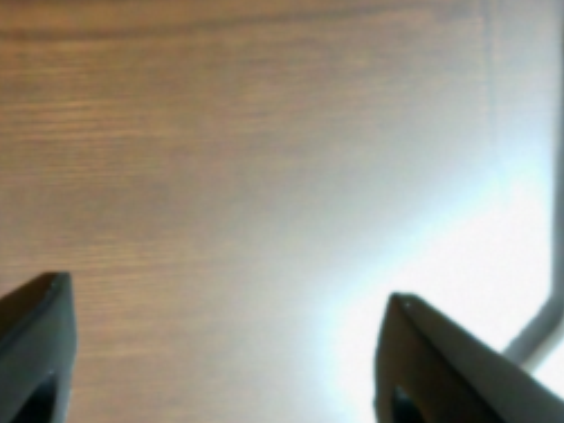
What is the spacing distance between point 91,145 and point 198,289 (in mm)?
58

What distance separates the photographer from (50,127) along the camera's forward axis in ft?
0.59

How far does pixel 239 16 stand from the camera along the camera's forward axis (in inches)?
6.77

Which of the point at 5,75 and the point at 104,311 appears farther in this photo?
the point at 104,311

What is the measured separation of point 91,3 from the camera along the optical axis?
0.546ft

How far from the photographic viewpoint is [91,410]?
0.23m

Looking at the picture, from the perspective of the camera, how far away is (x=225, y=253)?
0.666 ft

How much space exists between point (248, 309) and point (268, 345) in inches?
0.65

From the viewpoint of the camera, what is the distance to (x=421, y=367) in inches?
3.10

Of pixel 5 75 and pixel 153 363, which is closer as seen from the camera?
pixel 5 75

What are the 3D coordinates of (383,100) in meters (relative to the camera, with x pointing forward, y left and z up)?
(0.187, -0.029, 0.032)

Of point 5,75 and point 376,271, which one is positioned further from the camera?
point 376,271

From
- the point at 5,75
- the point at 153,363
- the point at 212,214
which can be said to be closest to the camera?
the point at 5,75

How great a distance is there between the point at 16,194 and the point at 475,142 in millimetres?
137

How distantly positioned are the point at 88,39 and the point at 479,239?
0.440 feet

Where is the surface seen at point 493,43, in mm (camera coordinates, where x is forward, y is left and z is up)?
(183, -59, 47)

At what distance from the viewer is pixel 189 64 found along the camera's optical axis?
0.18 metres

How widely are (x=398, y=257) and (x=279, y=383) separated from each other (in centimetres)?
6.3

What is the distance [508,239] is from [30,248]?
0.498ft

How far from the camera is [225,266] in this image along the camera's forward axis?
0.20m

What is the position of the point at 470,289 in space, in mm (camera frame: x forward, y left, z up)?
(220, -64, -26)

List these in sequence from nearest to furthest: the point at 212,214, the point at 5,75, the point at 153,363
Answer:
the point at 5,75 → the point at 212,214 → the point at 153,363

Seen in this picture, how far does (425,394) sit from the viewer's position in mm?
77
